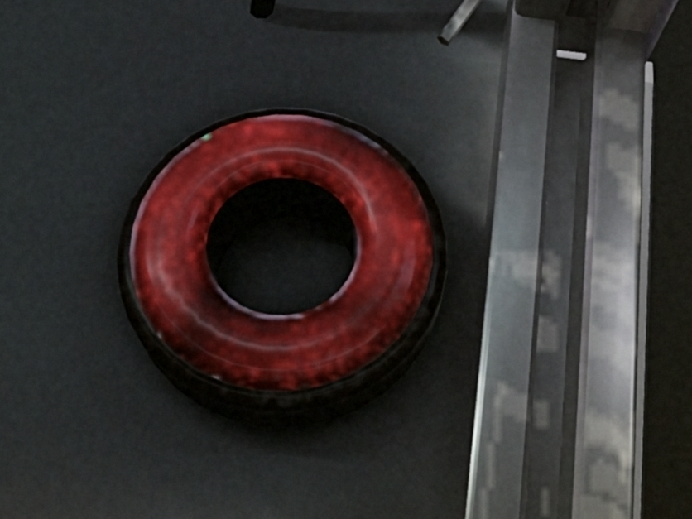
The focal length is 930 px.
> What distance separates point (624, 248) from the camera? A rough figure will do.
Approx. 18 cm
> For this image, determine the depth of point (543, 189). A rough figure will do.
Approx. 19 cm
> I'd like to know how much farther point (57, 139) is than point (380, 241) from where the camera is. A rough figure will do.
Approx. 3 cm
